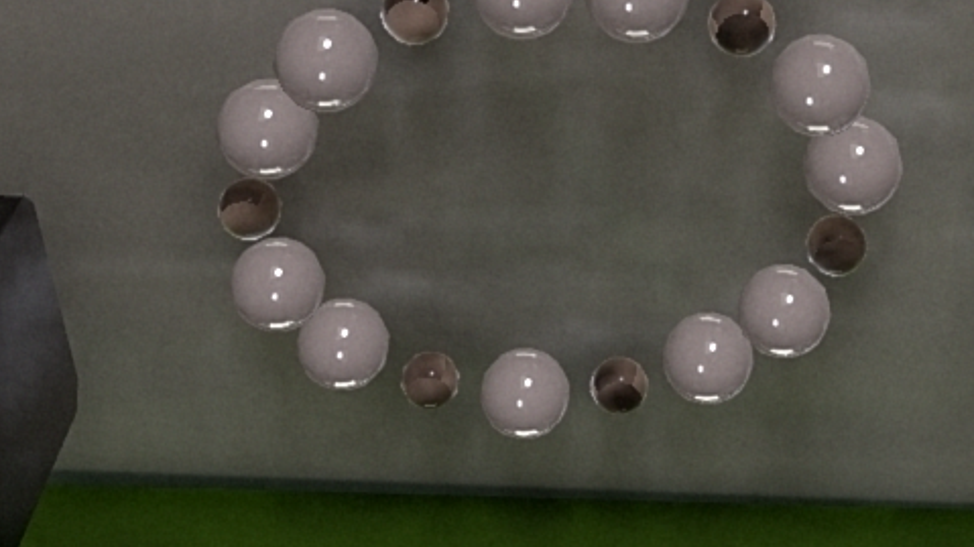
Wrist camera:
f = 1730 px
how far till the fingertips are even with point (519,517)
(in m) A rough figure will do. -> 0.01 meters in the pointing direction.
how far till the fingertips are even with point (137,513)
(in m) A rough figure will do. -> 0.01 meters in the pointing direction.
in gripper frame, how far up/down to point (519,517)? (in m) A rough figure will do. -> The gripper's vertical error to point (519,517), expressed in its own frame, is 0.04 meters down.
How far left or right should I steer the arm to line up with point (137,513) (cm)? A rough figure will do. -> Something like 4 centimeters to the left.
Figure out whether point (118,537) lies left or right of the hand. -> left
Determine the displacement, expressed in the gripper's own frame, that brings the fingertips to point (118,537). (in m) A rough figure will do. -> The gripper should go 0.04 meters to the left, 0.04 meters down and 0.01 meters forward.
